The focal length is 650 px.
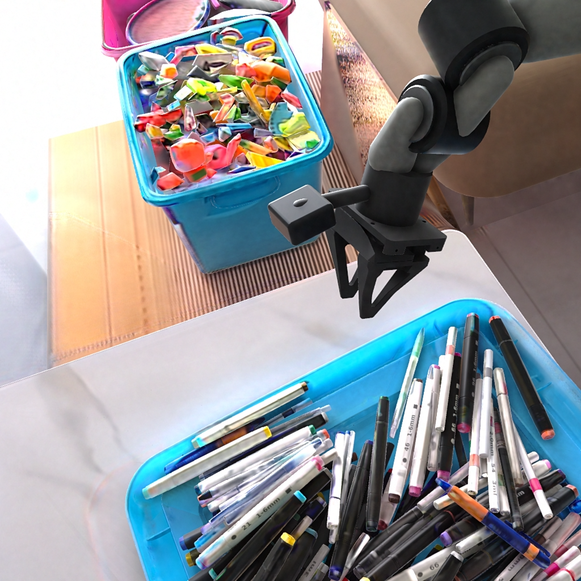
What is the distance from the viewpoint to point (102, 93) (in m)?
1.820

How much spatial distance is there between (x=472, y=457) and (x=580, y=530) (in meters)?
0.118

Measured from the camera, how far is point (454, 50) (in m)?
0.447

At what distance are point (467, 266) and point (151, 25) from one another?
1.130m

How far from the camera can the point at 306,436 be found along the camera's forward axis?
27.22 inches

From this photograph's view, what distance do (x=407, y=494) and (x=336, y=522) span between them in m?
0.094

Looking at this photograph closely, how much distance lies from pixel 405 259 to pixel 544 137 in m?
0.716

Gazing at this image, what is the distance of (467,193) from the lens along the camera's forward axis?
123.6 cm

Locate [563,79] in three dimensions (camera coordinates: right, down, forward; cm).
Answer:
(43.7, -33.8, 104.4)

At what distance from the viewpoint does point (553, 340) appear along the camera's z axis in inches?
47.86

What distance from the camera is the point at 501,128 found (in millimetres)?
1084

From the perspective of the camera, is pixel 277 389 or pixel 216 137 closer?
pixel 277 389

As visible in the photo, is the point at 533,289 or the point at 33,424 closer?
the point at 33,424

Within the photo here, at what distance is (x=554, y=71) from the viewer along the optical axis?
1.036m

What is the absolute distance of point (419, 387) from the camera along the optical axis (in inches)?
28.49

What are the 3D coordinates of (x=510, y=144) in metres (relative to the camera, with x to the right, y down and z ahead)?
(0.380, -0.252, 1.124)

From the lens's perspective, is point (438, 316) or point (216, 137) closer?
point (438, 316)
